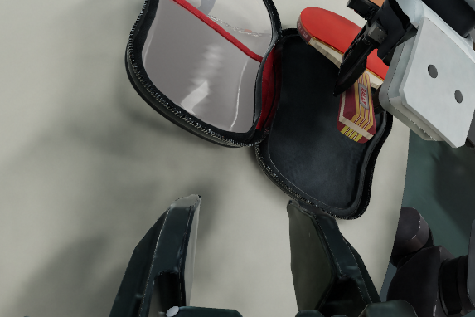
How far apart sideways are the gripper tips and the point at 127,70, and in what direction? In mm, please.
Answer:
Left: 61 mm
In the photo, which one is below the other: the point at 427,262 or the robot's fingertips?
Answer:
The point at 427,262
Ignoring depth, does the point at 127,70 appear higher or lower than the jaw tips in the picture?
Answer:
Higher
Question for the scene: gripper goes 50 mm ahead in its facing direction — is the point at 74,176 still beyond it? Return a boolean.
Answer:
False
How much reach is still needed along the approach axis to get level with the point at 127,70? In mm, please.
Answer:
43 mm
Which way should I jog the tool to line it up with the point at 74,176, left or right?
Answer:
Left
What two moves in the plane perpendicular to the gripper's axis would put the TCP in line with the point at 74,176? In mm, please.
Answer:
Left: 106 mm, down: 12 mm
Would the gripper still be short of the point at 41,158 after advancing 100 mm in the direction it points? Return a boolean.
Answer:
False
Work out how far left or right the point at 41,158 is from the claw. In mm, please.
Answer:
Left: 133 mm
